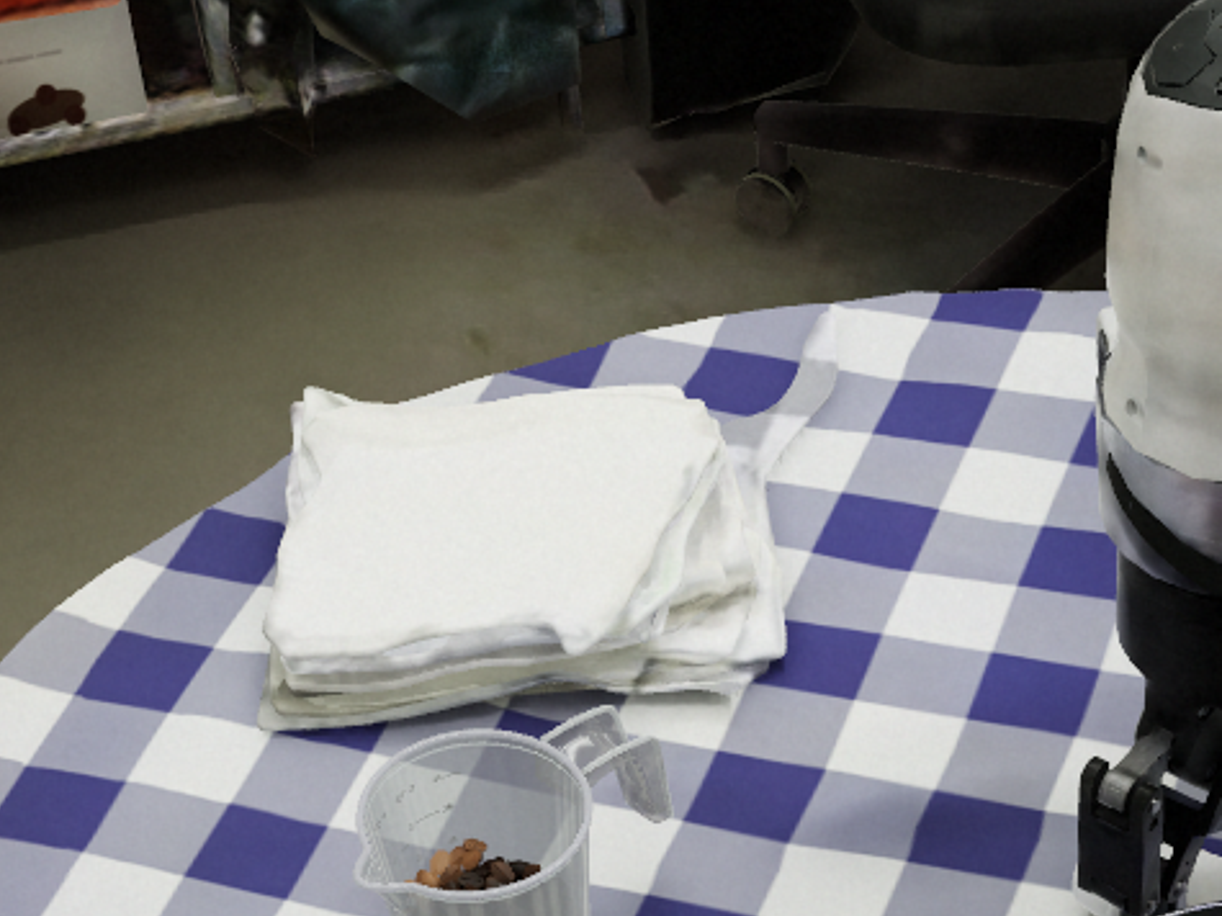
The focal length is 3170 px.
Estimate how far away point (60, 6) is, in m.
2.678
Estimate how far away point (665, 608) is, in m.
1.251
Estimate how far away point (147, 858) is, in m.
1.240
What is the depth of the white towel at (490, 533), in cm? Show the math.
True size ≈ 16.8 cm
Endpoints: (288, 529), (686, 538)
Size in the image = √((686 - 288)² + (538 - 529)²) = 398 px
Distance = focal length · true size / size in the image = 3170 · 16.8 / 398 = 133.8 cm
